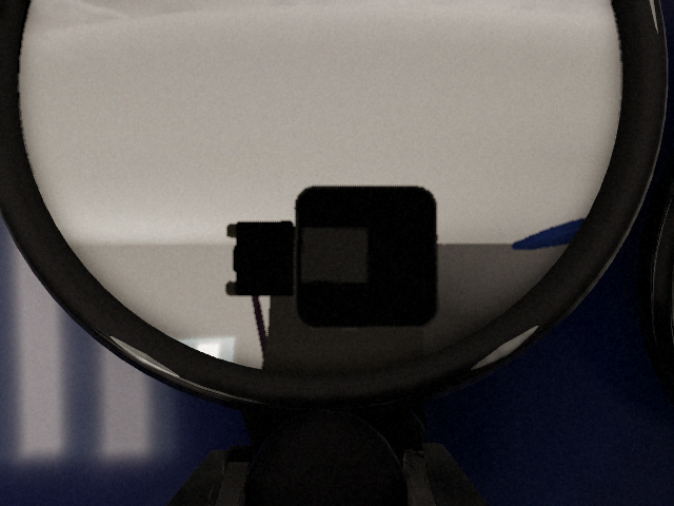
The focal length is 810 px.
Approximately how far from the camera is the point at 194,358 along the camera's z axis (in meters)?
0.09

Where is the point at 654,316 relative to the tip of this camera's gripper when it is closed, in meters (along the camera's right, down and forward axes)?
(0.046, -0.019, 0.017)

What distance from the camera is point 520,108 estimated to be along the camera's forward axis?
0.09 m

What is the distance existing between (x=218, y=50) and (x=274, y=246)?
2.4 cm

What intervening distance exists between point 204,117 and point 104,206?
0.61 inches

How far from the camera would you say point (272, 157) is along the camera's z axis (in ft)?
0.30

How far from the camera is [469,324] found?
92 mm

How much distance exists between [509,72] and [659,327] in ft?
0.15

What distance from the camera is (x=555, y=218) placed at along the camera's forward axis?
9.3 centimetres

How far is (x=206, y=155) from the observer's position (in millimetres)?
93

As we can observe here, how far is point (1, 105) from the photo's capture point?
9.3cm

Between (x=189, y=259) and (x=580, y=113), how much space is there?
4.8cm

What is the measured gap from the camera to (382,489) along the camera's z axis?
8.5 cm

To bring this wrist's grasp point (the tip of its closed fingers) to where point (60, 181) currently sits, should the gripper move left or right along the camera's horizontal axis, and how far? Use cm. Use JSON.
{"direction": "left", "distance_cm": 3.1}

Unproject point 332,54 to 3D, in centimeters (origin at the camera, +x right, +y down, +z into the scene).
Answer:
(-0.1, -2.3, 9.3)

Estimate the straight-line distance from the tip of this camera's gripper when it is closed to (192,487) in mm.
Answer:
20

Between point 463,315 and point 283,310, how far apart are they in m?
0.02

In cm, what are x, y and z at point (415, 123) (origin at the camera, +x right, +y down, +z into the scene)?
(0.9, -1.5, 9.2)

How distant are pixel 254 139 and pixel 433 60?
22 mm

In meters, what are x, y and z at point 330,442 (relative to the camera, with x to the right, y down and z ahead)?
(-0.001, 0.020, 0.086)

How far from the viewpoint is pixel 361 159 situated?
3.62 inches
